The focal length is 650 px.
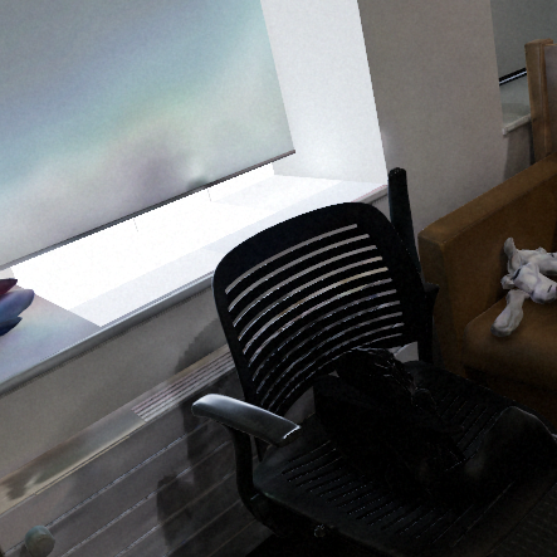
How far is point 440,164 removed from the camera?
1.888 m

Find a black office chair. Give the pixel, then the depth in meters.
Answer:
(268, 492), 1.223 meters

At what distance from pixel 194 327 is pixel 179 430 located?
23.4 cm

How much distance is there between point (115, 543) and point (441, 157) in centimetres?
131.3

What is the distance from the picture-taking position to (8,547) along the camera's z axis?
3.937ft

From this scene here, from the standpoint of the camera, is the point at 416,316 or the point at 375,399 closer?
the point at 375,399

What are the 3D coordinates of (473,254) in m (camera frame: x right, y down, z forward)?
(0.502, -0.062, 1.663)

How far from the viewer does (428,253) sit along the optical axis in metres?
1.647

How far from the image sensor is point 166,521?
54.89 inches

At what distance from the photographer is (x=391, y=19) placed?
167.8cm

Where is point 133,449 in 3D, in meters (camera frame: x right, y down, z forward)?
(-0.284, 0.337, 1.315)

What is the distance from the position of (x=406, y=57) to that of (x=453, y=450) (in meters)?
1.061

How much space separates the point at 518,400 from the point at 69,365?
1.120 m

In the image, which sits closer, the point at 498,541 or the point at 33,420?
the point at 498,541

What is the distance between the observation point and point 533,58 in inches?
77.10

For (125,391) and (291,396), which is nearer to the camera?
(291,396)

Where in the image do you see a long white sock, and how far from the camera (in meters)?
[517,298], 1.631 meters

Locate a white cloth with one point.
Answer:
(543, 294)

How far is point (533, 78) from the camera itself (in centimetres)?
198.4

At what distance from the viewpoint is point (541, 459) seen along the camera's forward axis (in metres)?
1.060
